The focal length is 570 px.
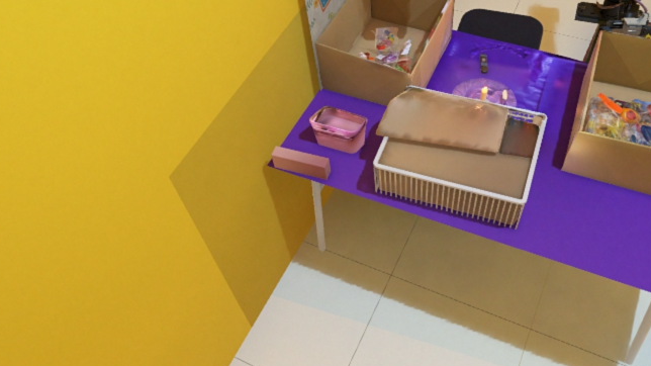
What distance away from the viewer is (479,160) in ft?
4.868

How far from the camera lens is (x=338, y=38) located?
1833 millimetres

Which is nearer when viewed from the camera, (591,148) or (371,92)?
(591,148)

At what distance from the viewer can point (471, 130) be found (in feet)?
4.958

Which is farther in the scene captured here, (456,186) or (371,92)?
(371,92)

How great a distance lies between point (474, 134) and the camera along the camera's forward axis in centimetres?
150.3

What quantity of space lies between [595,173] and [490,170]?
0.314m

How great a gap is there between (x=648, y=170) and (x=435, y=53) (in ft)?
2.316

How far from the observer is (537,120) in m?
1.546

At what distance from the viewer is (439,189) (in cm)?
148.4

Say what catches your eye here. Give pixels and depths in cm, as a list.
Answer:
- white plastic basket [491,166]: 146.8 cm
- pink basket [328,131]: 164.8 cm

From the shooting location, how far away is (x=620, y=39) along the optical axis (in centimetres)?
161.8

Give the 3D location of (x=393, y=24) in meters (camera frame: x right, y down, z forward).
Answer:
(0.238, -0.550, 2.000)

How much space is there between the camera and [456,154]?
1501mm

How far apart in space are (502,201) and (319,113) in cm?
57.7

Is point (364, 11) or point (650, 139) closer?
point (650, 139)

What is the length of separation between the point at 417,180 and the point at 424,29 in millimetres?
709

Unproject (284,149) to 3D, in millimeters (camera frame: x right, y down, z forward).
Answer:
(-117, -97, 1649)
